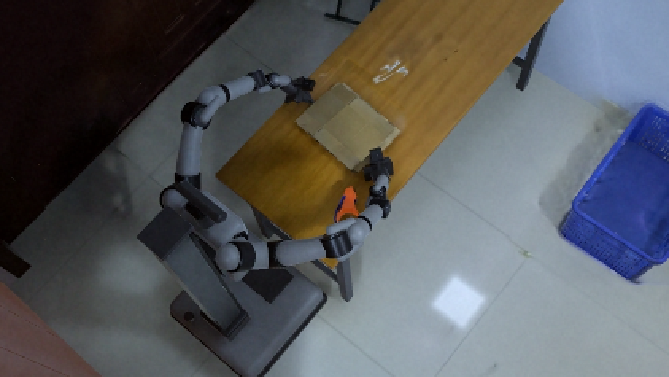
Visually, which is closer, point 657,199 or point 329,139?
point 329,139

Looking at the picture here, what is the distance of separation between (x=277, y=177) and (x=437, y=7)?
93.2 centimetres

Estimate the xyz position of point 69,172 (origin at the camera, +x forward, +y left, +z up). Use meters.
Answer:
(3.561, 1.241, 0.074)

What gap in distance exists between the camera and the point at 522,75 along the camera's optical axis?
3569 mm

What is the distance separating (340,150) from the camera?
2.73 metres

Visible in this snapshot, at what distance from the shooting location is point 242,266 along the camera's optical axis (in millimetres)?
2304

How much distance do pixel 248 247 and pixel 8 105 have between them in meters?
1.30

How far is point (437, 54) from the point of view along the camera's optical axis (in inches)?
114.15

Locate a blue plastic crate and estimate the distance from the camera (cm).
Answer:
(645,212), 340.0 cm

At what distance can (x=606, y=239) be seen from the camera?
10.298ft

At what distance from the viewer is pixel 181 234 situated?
2162 mm

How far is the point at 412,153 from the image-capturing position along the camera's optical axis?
274.7 cm

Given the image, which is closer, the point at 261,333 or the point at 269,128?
the point at 269,128

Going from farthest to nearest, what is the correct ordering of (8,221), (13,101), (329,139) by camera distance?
(8,221) > (13,101) > (329,139)

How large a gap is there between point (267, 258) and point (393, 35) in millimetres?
1064

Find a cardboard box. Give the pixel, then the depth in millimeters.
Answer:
(345, 128), 2763 millimeters

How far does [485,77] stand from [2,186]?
6.687 feet

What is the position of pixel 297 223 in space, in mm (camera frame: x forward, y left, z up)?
(2666, 127, -122)

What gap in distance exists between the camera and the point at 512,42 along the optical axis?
2904 millimetres
